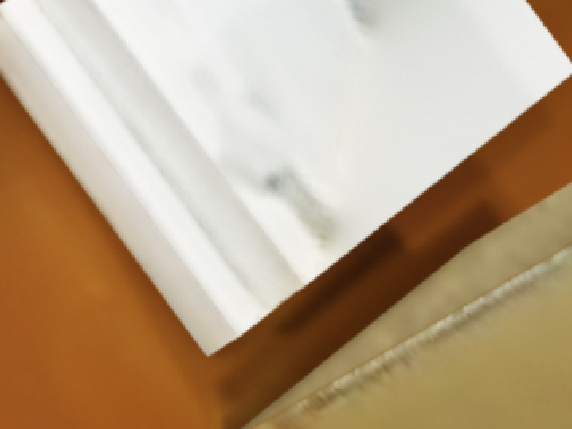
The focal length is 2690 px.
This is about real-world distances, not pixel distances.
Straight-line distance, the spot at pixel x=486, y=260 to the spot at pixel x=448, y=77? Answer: 89mm.
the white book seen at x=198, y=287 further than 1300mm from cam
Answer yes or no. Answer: No.
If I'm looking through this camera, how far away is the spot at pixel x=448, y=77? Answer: 847mm.
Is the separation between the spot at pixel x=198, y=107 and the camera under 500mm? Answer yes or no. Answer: No.
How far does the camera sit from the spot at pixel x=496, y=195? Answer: 901mm.
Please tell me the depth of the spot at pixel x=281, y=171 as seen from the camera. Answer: 801mm.
